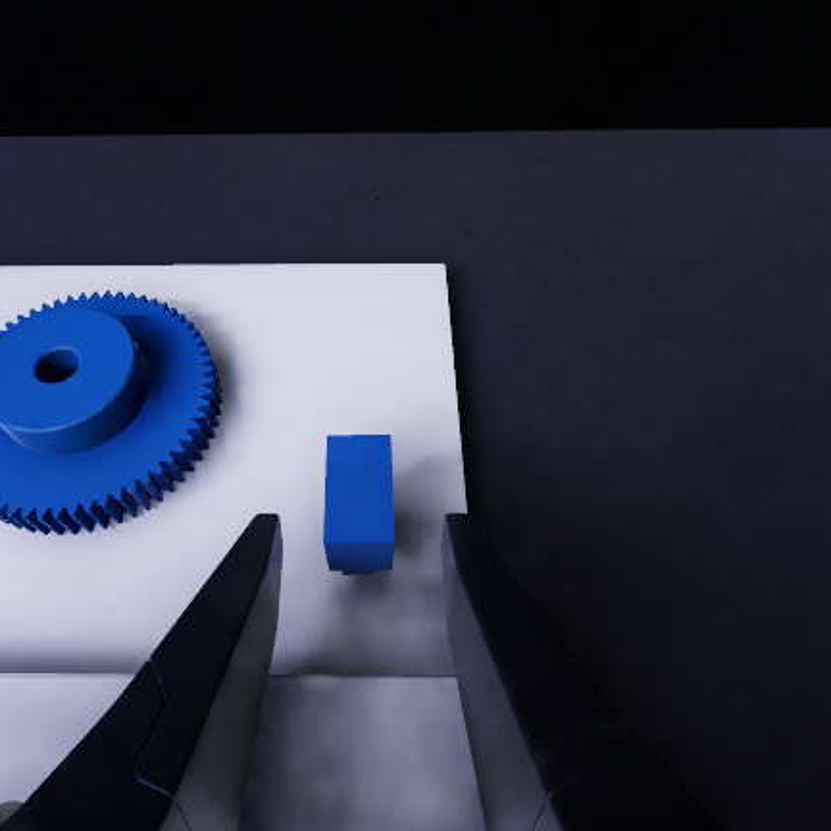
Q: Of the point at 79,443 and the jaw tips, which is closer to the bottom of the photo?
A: the jaw tips
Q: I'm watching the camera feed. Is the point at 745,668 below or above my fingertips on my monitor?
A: below
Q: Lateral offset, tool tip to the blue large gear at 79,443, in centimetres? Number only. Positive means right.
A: -6.0
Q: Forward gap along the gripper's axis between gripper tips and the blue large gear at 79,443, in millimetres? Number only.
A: 22
